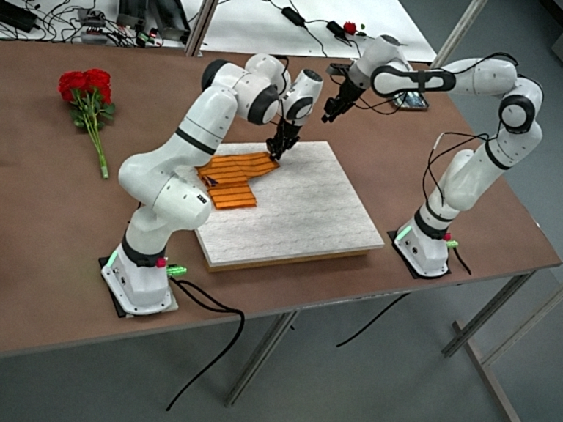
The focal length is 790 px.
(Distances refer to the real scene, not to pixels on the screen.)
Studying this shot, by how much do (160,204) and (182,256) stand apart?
0.428m

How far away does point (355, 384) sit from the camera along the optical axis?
10.604 ft

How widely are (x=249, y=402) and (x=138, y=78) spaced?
1266 mm

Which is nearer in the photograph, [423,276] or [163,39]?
[423,276]

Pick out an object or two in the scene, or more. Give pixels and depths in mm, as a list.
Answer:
- red flowers [92,89]: 2607 mm

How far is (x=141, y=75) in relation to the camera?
2.854 m

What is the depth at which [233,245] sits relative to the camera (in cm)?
237.3

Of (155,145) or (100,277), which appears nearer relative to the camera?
(100,277)

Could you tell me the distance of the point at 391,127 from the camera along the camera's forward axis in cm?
323.7

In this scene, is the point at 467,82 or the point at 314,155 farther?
the point at 314,155

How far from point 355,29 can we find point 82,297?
196.0 cm

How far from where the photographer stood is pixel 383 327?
11.457 ft

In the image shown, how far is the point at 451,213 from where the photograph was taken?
2629 mm

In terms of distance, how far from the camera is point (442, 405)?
131.14 inches

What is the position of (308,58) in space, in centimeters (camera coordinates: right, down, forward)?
(11.3, -64.0, 333.5)

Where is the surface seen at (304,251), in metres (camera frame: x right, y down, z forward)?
(0.072, 0.127, 2.470)

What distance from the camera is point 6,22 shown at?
2.754 m

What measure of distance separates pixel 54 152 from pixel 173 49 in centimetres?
76.7
